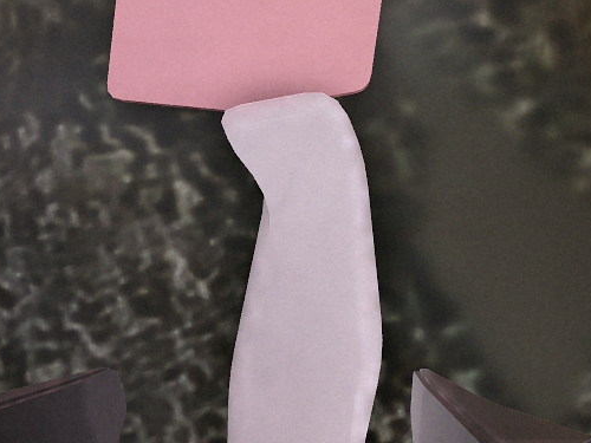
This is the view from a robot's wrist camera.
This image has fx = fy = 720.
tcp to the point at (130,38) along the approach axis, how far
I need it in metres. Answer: 0.089 metres from the fingertips.
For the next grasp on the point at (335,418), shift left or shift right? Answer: Should be right.
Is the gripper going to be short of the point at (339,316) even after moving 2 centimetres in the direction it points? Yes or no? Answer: yes
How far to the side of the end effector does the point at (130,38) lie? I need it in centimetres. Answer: Roughly 4.1 centimetres left.
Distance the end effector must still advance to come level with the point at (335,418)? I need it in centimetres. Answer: The point at (335,418): 1.5 centimetres.
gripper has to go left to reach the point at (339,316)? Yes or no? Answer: no
